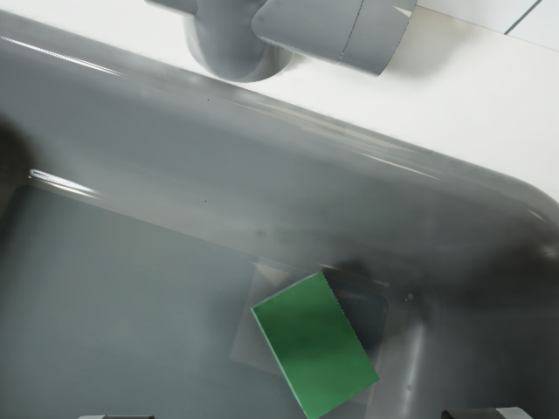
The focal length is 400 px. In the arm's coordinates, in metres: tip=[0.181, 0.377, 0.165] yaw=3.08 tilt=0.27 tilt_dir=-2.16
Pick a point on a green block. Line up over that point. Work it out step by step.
Green block: pixel (299, 313)
Where the gripper would land: (269, 375)
Gap right in the image ≈ 0.008 m
Gap up in the image ≈ 0.025 m
Image right, in the arm's axes = (cos(yaw), sin(yaw)) = (cos(3.08), sin(3.08)) = (-0.998, 0.062)
Image up, in the arm's axes = (-sin(yaw), cos(yaw)) = (-0.062, -0.998)
Move = gap right · image right + gap up · image up = 0.008 · (-0.998, 0.062) + 0.025 · (-0.062, -0.998) = (-0.010, -0.024) m
Goal = tip + move = (0.181, 0.377) + (-0.010, -0.024) = (0.171, 0.353) m
Length of the move = √((-0.010)² + (-0.024)²) = 0.026 m
Lined up before the move (within 0.02 m)? 0.026 ≥ 0.02, so no
